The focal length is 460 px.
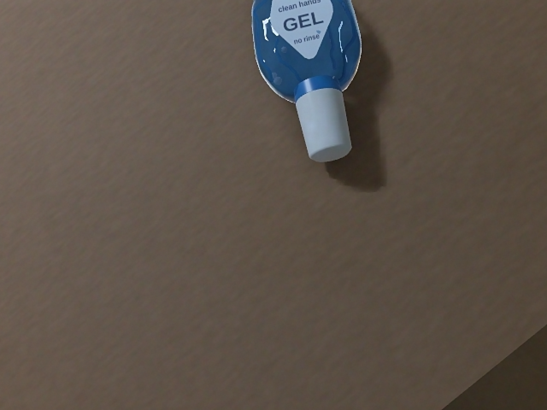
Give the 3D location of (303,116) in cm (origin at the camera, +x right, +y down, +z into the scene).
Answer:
(0.8, -2.4, 12.6)

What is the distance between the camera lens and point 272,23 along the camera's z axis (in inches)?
5.06

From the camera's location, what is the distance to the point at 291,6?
0.422 ft

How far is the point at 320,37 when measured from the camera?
0.12 metres

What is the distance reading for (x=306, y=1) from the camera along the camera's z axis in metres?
0.13

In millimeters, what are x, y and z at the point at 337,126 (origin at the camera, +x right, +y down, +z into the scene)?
(17, -21, 122)

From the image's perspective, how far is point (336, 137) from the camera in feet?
0.40

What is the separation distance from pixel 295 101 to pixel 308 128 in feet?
0.04

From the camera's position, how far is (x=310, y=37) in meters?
0.13

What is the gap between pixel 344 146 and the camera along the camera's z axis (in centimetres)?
12.2

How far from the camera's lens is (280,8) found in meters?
0.13

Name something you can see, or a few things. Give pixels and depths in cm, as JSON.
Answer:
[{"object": "blue hand sanitizer bottle", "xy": [298, 48], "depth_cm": 12.6}]
